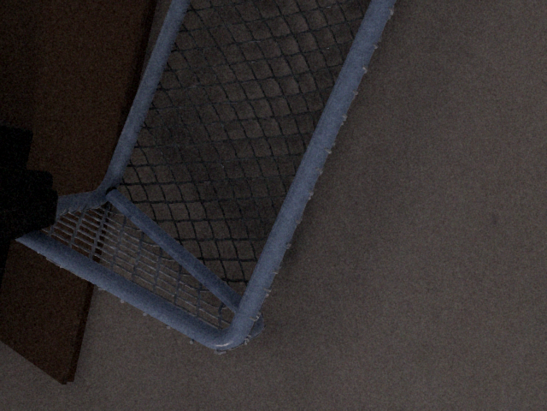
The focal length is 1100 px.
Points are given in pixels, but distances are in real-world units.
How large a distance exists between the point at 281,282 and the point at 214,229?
0.05 metres

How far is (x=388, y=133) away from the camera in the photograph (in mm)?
423

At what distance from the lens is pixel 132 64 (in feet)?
1.79

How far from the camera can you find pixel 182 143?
0.52 meters

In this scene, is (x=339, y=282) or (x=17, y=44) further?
(x=17, y=44)

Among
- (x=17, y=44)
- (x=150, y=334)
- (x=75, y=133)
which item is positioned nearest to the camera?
(x=150, y=334)

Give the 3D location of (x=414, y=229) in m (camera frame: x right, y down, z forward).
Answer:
(0.052, 0.009, 0.407)

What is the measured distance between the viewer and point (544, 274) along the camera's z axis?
0.36 meters

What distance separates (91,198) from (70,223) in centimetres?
6.1

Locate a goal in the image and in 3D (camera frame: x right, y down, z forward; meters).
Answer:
[320,141], at (0.017, -0.023, 0.394)

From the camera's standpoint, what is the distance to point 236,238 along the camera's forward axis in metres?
0.47

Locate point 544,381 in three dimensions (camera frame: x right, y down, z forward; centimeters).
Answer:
(8.8, 5.7, 35.8)

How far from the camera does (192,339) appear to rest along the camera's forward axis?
425 millimetres

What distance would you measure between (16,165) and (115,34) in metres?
0.10

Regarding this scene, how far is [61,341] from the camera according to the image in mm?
565

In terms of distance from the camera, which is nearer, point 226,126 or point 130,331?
point 226,126

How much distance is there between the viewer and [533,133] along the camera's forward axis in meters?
0.37

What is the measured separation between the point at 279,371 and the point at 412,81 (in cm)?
13.1
